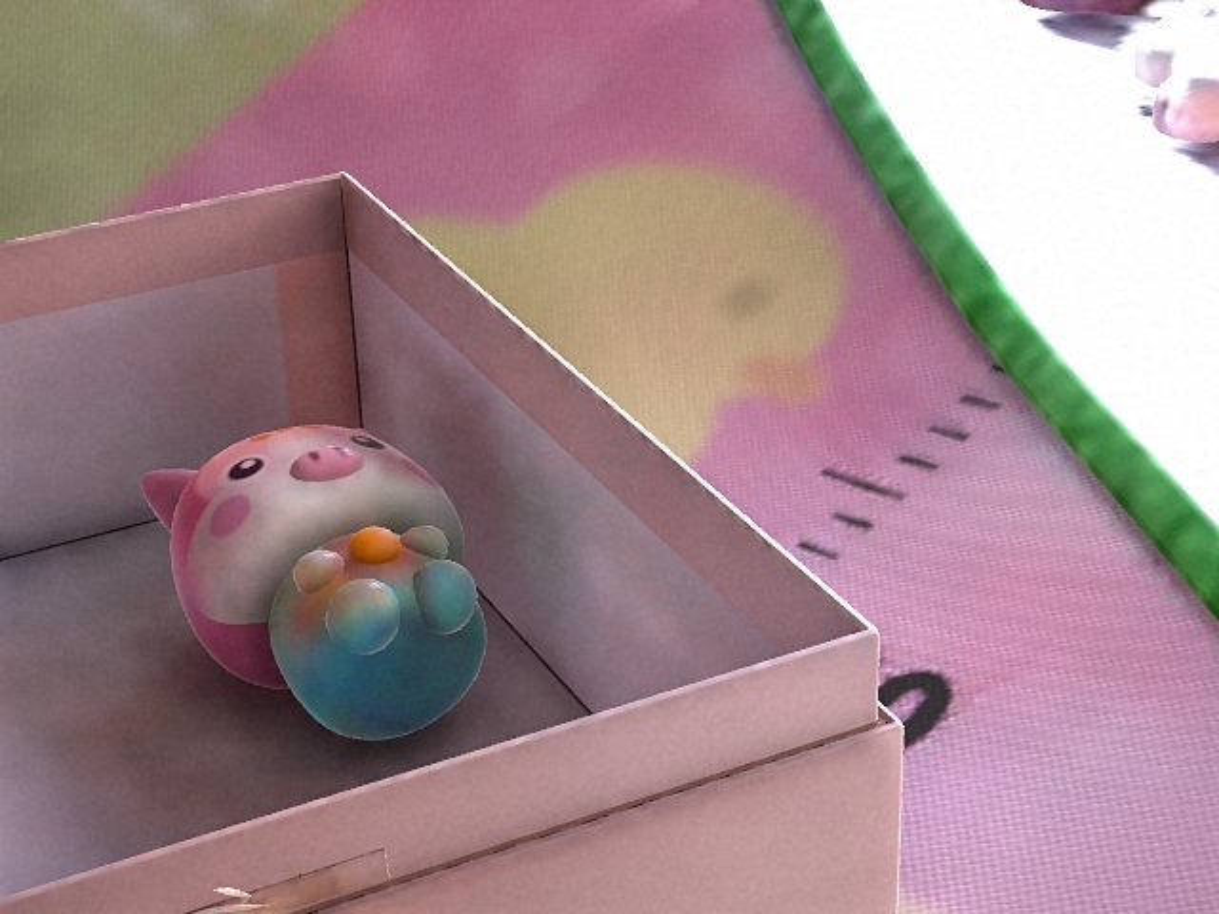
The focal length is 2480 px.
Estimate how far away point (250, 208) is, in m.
0.479
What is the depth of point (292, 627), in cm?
41.2
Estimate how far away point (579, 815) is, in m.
0.322
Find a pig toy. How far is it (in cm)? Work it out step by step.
Position in the image: (261, 581)
Edges: (194, 632), (464, 539)
Span in the image = sqrt((464 - 194)^2 + (632 - 539)^2) = 286 px
Physical span ≈ 5.0 cm
Distance from the camera = focal length * physical span / span in the image = 2480 * 5.0 / 286 = 43.4 cm
